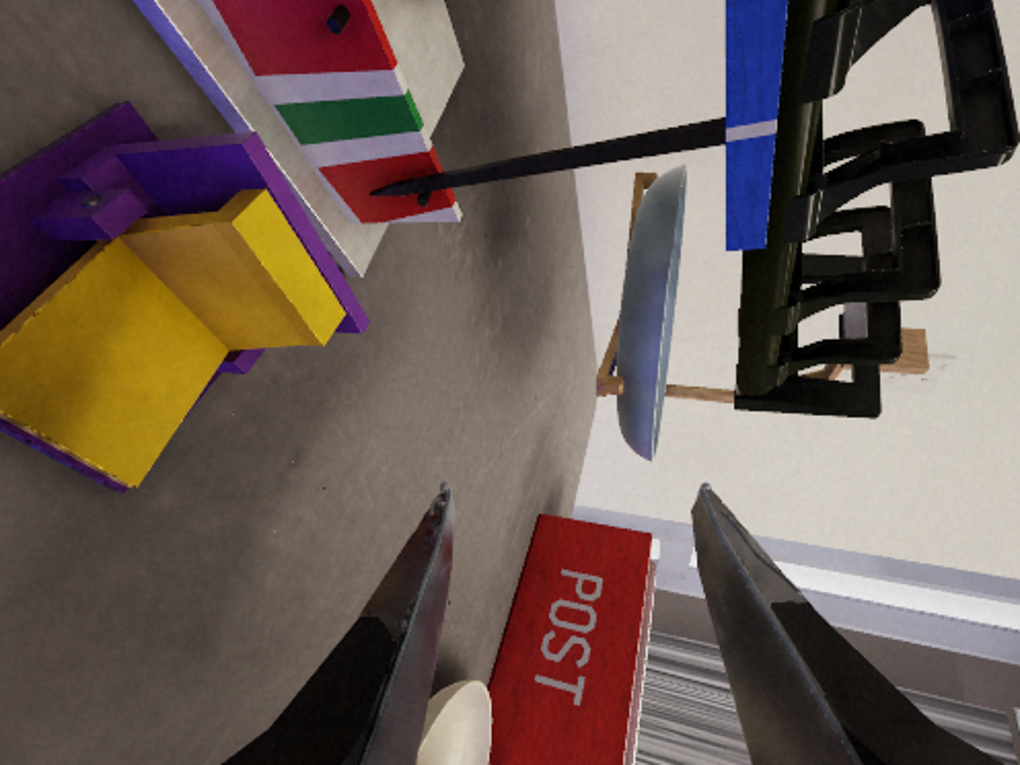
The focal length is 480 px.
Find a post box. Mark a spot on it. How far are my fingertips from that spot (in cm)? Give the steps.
Where the fingertips would meet: at (573, 501), depth ≈ 12.7 cm
Post box: at (578, 741), depth ≈ 44.5 cm
Forward = object depth − fingertip depth = 44.5 − 12.7 = 31.8 cm
Right of the fingertips ≈ 3.7 cm
Down from the fingertips ≈ 28.5 cm
Straight-line distance = √(forward² + right² + down²) = √(31.8² + 3.7² + 28.5²) = 42.9 cm
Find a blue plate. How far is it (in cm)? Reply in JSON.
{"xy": [646, 371], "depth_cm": 25.3}
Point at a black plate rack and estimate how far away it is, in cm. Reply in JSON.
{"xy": [907, 270], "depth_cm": 20.3}
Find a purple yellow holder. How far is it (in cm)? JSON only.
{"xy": [188, 276], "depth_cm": 12.3}
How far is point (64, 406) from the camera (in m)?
0.104
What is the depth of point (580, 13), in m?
0.481
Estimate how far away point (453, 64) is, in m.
0.281
